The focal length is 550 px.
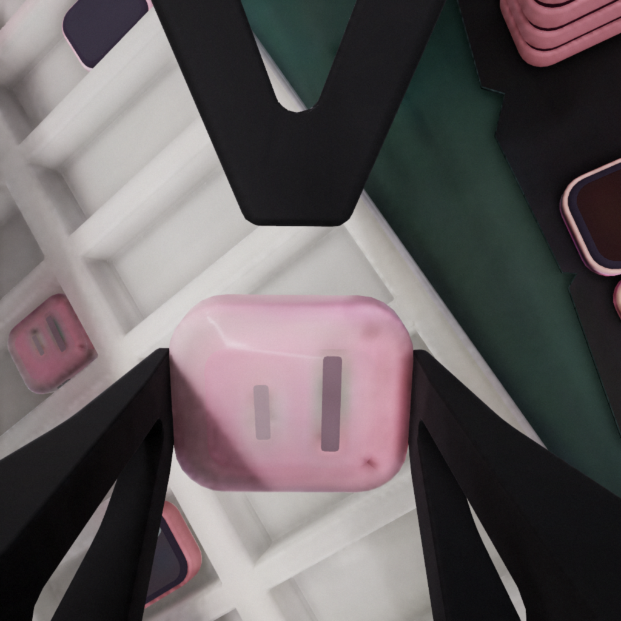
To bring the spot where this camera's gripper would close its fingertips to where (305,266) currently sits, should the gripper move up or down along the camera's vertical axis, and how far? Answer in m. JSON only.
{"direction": "up", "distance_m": 0.034}

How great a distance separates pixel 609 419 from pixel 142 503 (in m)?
0.20

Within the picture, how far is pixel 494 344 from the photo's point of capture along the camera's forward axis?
243 mm

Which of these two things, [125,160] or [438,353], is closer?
[438,353]

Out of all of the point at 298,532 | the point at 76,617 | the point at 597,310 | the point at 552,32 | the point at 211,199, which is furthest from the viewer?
the point at 211,199

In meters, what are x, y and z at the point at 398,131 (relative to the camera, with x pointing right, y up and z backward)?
(0.041, 0.084, -0.258)

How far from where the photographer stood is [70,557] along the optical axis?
291 mm

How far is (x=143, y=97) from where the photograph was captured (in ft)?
0.97

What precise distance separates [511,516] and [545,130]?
8.39 inches

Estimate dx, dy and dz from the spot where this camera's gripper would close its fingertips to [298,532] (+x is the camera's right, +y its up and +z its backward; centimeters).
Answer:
(-0.2, -9.0, -13.7)

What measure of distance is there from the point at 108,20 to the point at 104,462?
277mm

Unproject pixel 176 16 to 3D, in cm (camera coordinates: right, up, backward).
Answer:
(-1.6, 3.5, -6.5)

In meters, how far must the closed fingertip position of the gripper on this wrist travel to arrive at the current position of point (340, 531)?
0.14

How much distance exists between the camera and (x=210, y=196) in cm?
28.2

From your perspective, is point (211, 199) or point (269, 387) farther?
point (211, 199)

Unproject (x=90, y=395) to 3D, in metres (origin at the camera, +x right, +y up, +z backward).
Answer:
(-0.112, -0.043, -0.280)

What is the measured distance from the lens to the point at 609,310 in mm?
227

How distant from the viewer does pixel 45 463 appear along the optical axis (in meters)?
0.07

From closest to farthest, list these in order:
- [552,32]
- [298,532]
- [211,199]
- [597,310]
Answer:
[552,32] → [597,310] → [298,532] → [211,199]

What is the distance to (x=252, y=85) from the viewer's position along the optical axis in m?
0.07

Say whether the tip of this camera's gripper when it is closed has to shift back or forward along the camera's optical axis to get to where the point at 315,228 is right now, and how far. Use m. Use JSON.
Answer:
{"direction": "forward", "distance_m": 0.132}

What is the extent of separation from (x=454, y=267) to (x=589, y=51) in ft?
0.34

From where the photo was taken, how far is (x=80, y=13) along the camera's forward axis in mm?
290

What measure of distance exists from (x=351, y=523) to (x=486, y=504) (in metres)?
0.17

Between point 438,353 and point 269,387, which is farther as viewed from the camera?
point 438,353

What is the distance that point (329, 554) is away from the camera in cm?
23.6

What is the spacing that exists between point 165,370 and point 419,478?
54 millimetres
